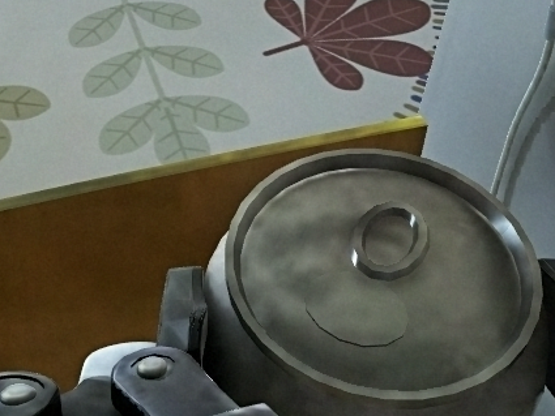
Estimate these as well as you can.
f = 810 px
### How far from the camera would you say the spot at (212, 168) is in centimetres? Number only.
44.0

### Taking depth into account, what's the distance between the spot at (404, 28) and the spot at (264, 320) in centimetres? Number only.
159.3

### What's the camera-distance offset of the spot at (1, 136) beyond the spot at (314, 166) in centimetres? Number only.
123.6

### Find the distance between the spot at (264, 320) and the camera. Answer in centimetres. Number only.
13.9

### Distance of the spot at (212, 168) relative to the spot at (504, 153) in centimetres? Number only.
56.1

